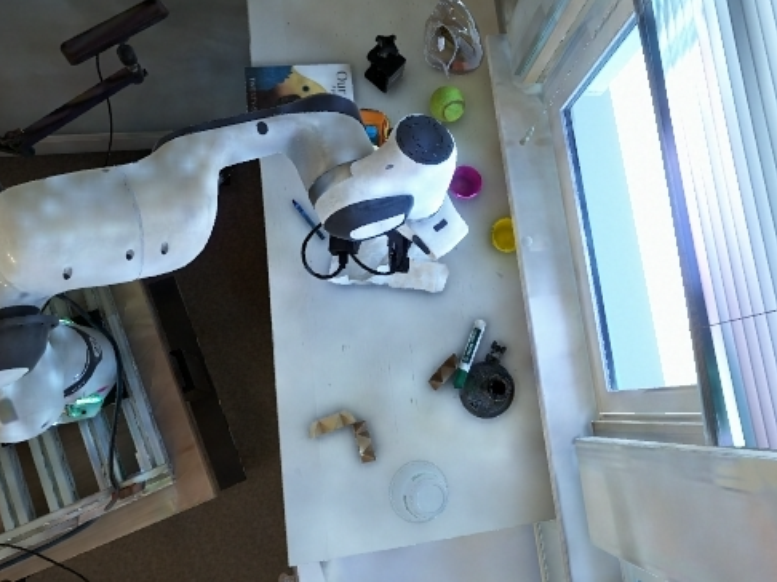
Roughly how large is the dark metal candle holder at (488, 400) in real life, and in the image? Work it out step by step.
Actual span ≈ 9.1 cm
Edge pixels: (475, 415), (500, 366)
Apparent span = √((500 − 475)² + (415 − 366)²) = 55 px
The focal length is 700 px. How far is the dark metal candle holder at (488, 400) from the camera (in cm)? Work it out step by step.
Depth = focal length × actual span / apparent span = 700 × 9.1 / 55 = 115.8 cm
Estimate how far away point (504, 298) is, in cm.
122.6
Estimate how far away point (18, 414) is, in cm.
86.9
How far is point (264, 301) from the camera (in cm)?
219.7
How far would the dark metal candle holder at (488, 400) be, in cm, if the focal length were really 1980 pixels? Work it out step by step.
Depth = focal length × actual span / apparent span = 1980 × 9.1 / 55 = 327.6 cm
